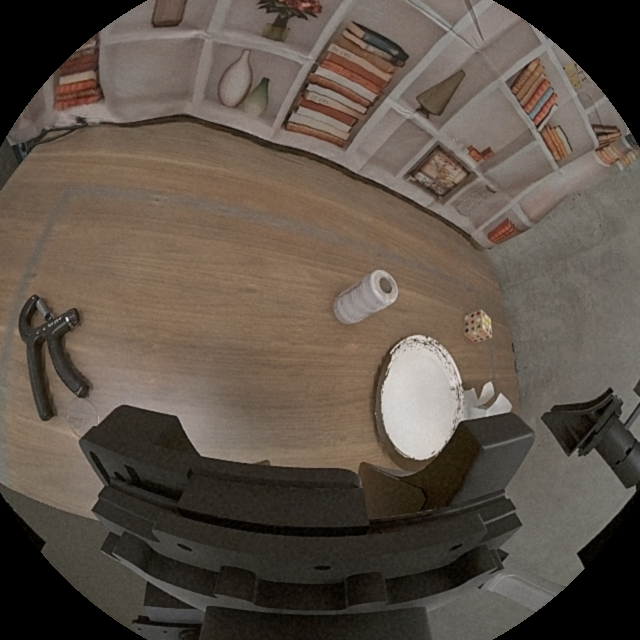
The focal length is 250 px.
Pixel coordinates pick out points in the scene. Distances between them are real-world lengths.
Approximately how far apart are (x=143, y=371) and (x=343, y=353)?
0.918ft

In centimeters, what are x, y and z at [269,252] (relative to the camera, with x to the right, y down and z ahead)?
(-7.7, -10.3, 36.9)

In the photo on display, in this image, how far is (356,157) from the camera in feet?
1.537

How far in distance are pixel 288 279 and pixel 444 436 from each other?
0.426 m

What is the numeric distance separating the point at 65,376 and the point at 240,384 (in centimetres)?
22.3

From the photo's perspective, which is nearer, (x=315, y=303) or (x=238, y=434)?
(x=238, y=434)

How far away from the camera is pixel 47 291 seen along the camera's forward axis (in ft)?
0.623

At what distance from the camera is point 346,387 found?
36.2 centimetres

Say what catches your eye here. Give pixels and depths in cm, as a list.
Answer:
- white thread spool [351,309]: 35.1 cm
- black grip strengthener [62,365]: 17.1 cm
- wooden cube [475,323]: 53.8 cm

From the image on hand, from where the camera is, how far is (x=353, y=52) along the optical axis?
0.244 m

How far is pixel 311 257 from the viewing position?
40.4cm

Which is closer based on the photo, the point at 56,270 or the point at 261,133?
the point at 56,270

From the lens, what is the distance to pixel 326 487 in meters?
0.034

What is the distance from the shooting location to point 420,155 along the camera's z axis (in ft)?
1.522

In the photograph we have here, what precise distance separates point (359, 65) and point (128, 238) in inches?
18.51

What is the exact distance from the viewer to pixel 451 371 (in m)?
0.479

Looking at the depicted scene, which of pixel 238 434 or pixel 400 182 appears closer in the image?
pixel 238 434

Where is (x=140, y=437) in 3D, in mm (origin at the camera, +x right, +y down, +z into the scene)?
(-37, 24, 38)
